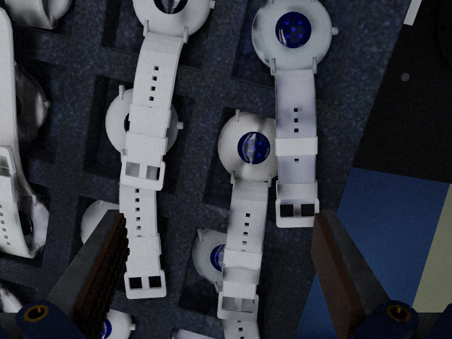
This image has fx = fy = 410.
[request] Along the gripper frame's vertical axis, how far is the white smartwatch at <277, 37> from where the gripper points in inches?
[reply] About 2.6 inches up.
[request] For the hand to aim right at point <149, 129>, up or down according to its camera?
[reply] Camera frame says up.
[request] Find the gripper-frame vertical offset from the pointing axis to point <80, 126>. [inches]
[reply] You need 0.6 inches up.
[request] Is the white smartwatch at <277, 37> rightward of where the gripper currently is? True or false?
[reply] True
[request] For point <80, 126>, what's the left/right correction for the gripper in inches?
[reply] 3.3 inches to the left.
